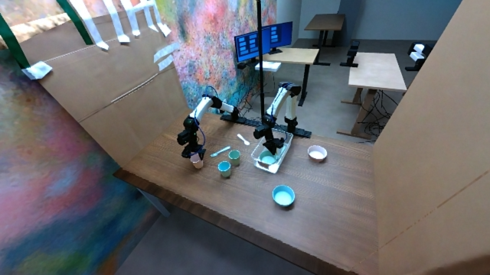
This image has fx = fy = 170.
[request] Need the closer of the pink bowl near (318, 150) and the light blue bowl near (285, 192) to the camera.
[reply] the light blue bowl
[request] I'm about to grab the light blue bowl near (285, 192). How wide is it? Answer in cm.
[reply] 11.6 centimetres
